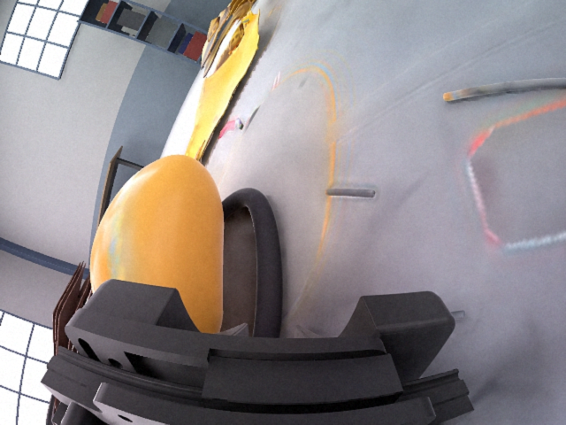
Find which of the yellow-orange hard hat near <156, 214> and the long thin tube near <531, 85> lies farther from the camera. the yellow-orange hard hat
Depth reading at the long yellow panel near <204, 124>? ~0.616 metres
Does the spot at <367, 178> or the spot at <226, 268> sit farther from the camera? the spot at <226, 268>
please estimate depth for the spot at <401, 50> ~0.146 metres
How far from the camera would you say the spot at <367, 186> is? ~0.147 metres
How far back from the lens is the spot at <161, 182>? ~0.150 metres
Which of the spot at <317, 144> and the spot at <445, 264> is at the front, depth-wise? the spot at <445, 264>
